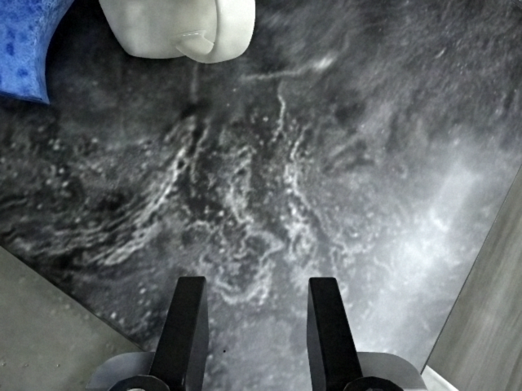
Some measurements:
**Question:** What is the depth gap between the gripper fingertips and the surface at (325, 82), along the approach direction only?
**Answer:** 7.4 in

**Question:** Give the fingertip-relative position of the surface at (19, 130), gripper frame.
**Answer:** Left: 4.8 in; up: 0.9 in; forward: 4.8 in

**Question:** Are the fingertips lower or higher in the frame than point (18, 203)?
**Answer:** Lower

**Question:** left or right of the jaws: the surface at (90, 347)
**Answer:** Left

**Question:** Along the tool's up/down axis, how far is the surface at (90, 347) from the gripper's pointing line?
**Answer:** Down: 6.2 in

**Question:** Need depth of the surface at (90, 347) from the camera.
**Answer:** 13.1 in

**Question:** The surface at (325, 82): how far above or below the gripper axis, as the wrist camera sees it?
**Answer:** Up: 1.6 in

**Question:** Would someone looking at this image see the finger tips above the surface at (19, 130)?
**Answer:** No

